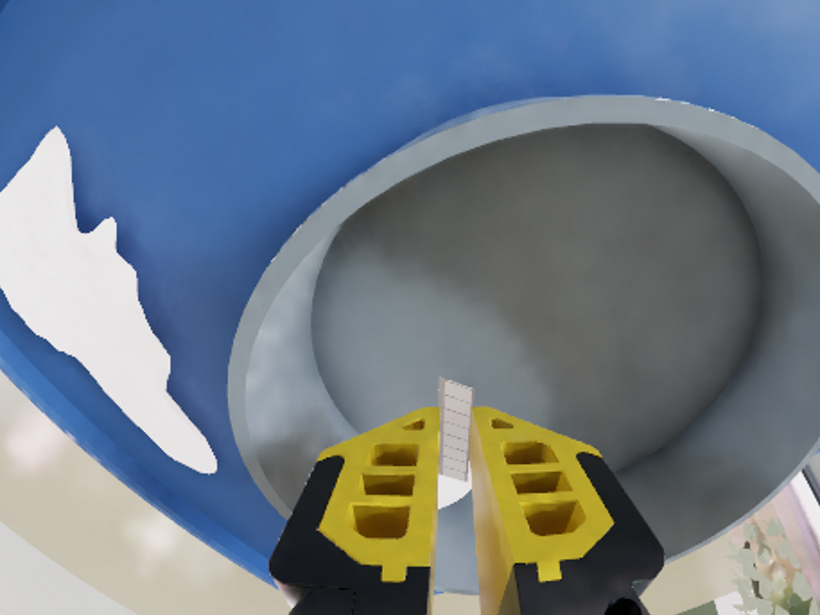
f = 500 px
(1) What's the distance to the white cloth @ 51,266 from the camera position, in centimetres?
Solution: ~14.0 cm.
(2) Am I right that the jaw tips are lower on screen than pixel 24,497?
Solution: No.
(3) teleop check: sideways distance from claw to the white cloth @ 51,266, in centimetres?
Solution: Left 13.9 cm.
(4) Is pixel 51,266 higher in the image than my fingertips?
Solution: Yes.
